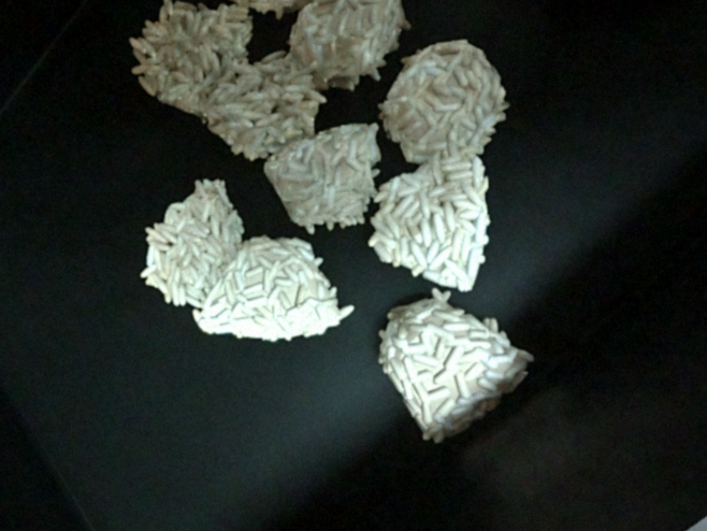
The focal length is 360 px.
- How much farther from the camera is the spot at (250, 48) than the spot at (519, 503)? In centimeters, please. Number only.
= 4.8
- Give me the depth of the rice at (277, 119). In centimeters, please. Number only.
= 8.7
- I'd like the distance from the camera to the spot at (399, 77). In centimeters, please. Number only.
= 8.3
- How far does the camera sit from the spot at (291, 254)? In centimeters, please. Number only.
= 8.3
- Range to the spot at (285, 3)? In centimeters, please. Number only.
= 9.5
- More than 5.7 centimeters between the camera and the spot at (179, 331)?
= yes
